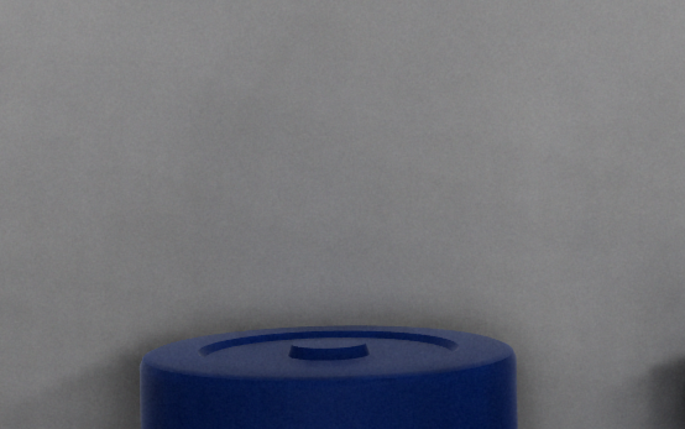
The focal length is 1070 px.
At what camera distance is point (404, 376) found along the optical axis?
8.1 centimetres

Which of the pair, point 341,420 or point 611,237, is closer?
point 341,420

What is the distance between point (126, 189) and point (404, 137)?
0.097ft

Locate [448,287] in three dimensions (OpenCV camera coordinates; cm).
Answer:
(1.1, 0.8, 11.3)

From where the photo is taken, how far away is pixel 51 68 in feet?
0.370

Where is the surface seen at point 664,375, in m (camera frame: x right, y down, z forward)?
(0.034, 0.017, 0.113)

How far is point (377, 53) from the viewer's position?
0.113 metres

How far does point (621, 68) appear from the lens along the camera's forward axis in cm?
11.3

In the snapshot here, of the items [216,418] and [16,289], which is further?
[16,289]

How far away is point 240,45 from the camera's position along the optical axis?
0.370 ft

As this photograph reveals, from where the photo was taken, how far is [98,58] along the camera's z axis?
11.3 centimetres

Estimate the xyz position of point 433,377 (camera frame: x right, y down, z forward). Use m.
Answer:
(0.007, 0.012, 0.082)

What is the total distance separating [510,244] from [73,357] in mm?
47

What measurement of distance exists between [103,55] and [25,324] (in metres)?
0.029

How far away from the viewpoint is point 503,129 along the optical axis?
4.44 inches

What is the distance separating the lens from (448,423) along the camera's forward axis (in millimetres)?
82

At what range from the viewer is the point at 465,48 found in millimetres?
113

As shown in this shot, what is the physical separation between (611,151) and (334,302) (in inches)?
1.31

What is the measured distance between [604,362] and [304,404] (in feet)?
0.149

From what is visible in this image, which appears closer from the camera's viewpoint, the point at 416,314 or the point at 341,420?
the point at 341,420
